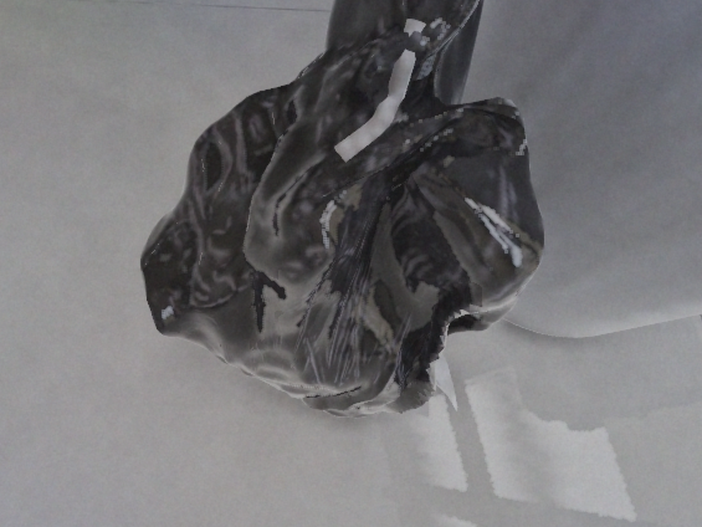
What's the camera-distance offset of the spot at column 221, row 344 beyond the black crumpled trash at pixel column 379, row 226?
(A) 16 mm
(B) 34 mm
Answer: B
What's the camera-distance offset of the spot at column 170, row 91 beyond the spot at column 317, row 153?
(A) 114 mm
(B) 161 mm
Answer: B
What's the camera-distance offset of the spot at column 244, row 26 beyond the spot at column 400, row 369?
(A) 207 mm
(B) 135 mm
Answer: B
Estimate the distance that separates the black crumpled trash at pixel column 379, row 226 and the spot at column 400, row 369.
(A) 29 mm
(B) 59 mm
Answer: B
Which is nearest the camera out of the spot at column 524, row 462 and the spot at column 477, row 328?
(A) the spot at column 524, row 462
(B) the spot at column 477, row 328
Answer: B
